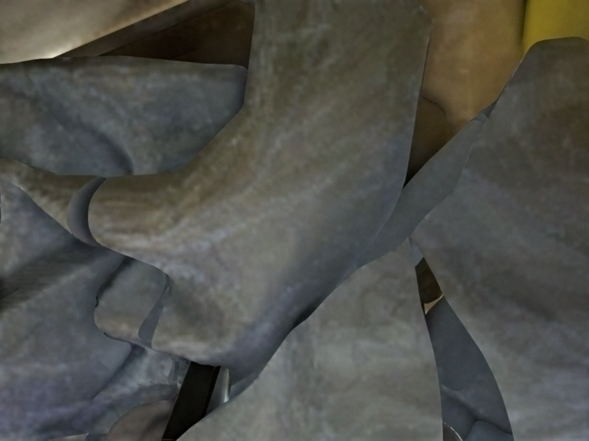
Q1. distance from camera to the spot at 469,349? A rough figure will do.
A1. Approximately 0.12 m.

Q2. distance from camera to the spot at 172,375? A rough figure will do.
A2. Approximately 0.14 m.

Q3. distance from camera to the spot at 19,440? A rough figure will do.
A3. Approximately 0.07 m.

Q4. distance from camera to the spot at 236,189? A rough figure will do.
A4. Approximately 0.05 m.

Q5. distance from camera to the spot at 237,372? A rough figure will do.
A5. Approximately 0.09 m.

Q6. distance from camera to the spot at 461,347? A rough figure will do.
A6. Approximately 0.13 m.

